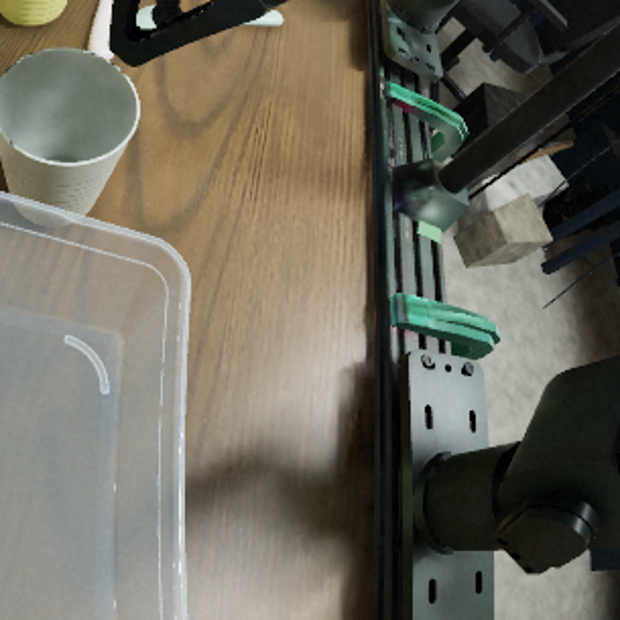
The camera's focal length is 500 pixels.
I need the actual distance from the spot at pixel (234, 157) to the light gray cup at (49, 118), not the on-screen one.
About 14.3 centimeters.
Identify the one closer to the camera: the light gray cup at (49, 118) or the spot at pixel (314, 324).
The light gray cup at (49, 118).
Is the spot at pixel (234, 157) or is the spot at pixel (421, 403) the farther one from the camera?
The spot at pixel (234, 157).
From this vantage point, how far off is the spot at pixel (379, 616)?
About 28.4 centimeters.
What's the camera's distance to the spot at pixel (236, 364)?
About 30.8 centimeters.
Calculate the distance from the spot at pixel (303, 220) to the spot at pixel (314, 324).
About 8.1 centimeters.
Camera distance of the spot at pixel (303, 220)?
About 37.2 centimeters.
